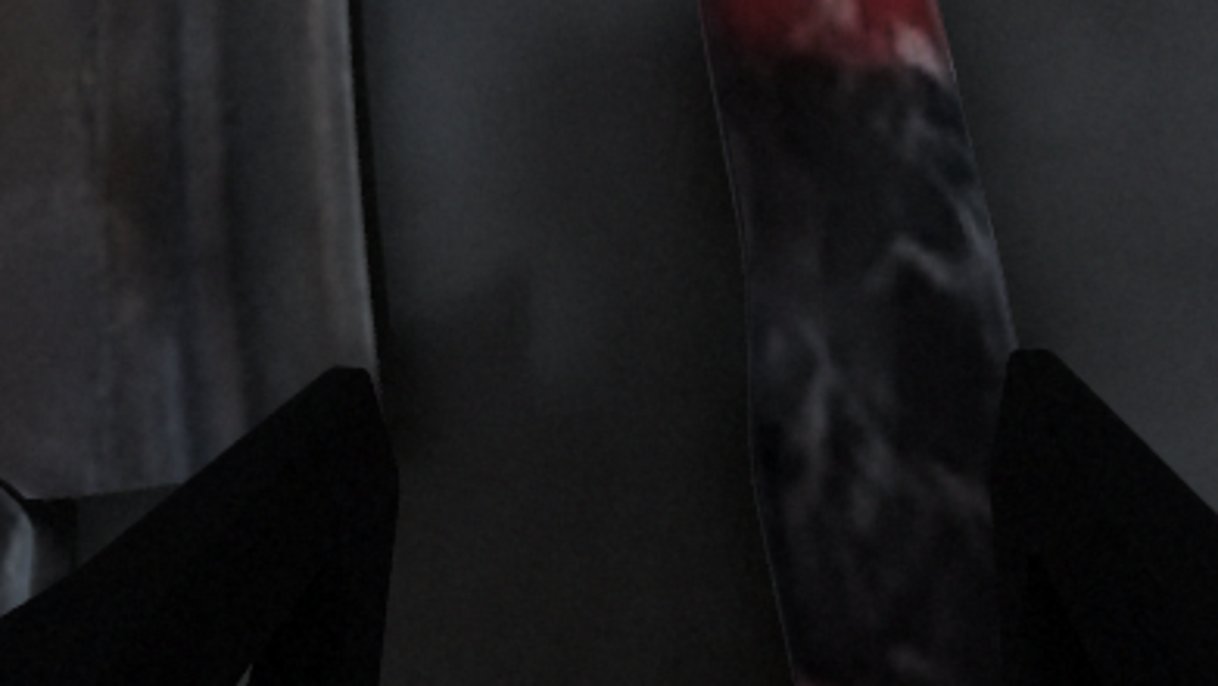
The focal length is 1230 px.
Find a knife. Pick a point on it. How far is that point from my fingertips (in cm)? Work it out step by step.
Where the fingertips would meet: pixel (682, 423), depth ~ 9.3 cm
Knife: pixel (855, 14), depth ~ 17.1 cm
Ahead = object depth - fingertip depth = 17.1 - 9.3 = 7.8 cm
Right of the fingertips ~ 1.9 cm
Down from the fingertips ~ -4.1 cm
Total distance = sqrt(ahead**2 + right**2 + down**2) = sqrt(7.8**2 + 1.9**2 + (-4.1)**2) = 9.0 cm
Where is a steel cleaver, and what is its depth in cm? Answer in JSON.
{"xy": [45, 322], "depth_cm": 17.0}
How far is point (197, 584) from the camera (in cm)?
6.0
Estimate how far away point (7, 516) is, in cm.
15.6
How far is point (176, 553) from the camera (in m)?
0.061
